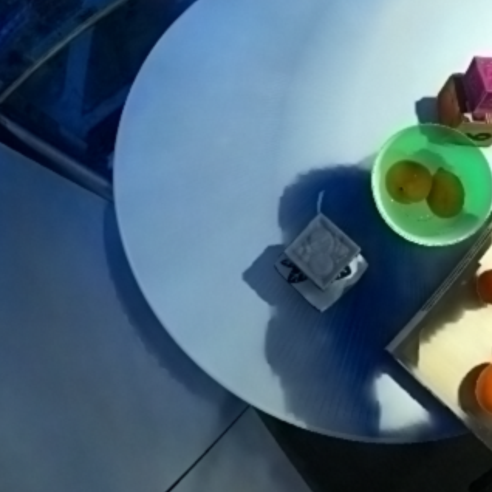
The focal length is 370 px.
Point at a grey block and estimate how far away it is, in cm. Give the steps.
Location: (314, 260)
Opposite edges: (301, 273), (340, 230)
Apparent size = sqrt((340 - 301)^2 + (273 - 230)^2) = 58 px
Physical size: about 5.5 cm
Distance = focal length * physical size / apparent size = 370 * 5.5 / 58 = 35.1 cm
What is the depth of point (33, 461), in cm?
40.4
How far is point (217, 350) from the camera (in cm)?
47.5
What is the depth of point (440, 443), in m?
1.357
